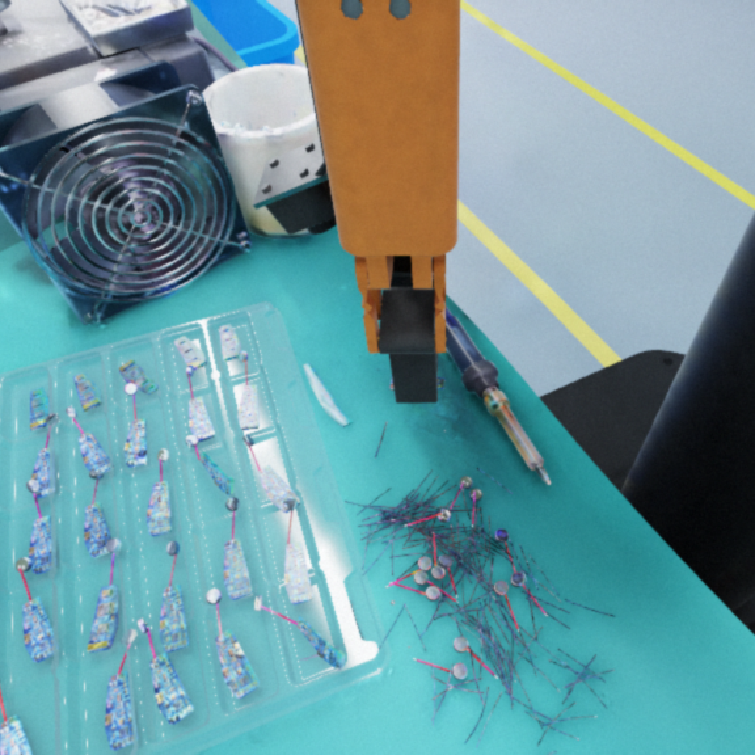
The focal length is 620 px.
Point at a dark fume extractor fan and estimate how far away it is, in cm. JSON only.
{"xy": [180, 194], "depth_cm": 38.0}
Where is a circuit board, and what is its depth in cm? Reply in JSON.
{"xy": [17, 735], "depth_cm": 24.7}
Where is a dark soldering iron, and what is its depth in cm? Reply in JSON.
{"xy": [460, 350], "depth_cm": 35.2}
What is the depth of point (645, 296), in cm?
144.8
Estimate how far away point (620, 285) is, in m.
1.471
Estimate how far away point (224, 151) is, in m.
0.382
